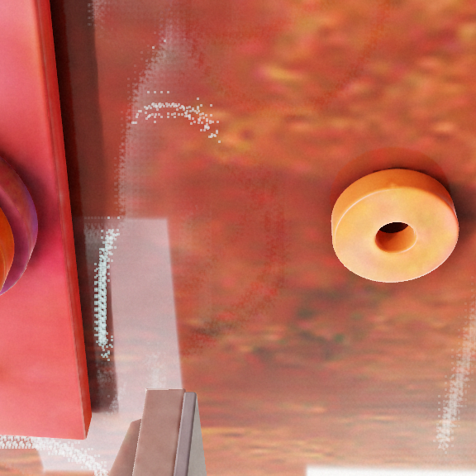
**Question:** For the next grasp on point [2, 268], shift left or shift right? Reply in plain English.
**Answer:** For point [2, 268], it's left.

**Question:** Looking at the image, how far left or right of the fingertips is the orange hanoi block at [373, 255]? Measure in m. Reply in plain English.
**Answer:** Approximately 0.010 m right.

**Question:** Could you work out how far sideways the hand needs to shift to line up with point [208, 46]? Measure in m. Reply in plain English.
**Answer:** I'd say 0.028 m left.

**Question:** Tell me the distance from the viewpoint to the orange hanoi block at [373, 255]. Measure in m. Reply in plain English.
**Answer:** Around 0.187 m.

